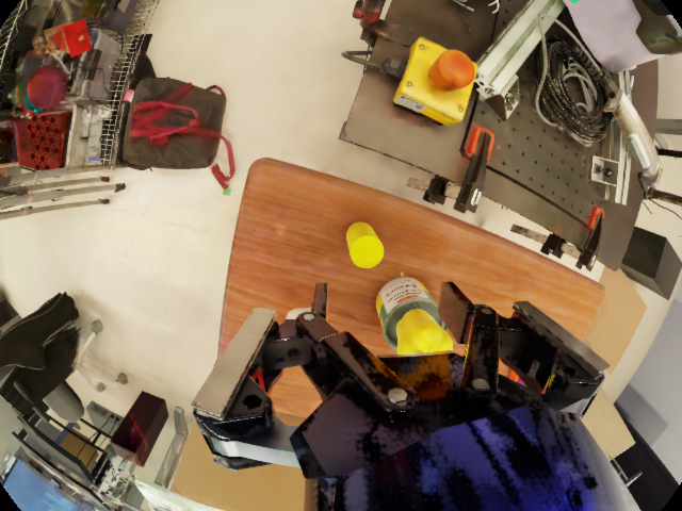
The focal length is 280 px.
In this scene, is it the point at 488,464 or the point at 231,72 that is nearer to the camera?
the point at 488,464

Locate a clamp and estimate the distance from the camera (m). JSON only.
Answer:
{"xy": [596, 215], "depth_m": 0.322}

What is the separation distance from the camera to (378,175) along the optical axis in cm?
101.3

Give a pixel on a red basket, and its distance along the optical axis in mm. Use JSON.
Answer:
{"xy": [49, 154], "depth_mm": 638}

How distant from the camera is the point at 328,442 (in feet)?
0.20

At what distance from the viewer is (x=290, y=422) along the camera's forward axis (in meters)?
0.40

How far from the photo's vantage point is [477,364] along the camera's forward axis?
7.8cm

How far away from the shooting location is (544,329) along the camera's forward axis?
9.7 centimetres

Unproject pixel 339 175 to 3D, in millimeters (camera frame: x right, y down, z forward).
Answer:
(-6, -295, 1009)

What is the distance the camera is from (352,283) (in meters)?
0.32

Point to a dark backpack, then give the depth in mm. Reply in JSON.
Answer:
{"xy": [158, 106], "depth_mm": 697}

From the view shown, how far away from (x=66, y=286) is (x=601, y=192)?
2231 mm

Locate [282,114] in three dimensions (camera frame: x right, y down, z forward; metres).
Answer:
(-0.212, -0.515, 0.928)

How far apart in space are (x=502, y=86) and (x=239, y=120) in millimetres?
939

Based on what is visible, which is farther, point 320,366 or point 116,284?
point 116,284

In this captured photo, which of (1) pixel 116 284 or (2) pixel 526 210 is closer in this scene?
(2) pixel 526 210

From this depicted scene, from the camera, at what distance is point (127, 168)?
947 mm

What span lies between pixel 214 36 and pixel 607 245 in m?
1.38

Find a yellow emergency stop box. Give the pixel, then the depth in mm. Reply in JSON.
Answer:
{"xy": [423, 80], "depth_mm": 236}

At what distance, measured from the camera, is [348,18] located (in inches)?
31.84

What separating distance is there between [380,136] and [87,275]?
163.8 centimetres
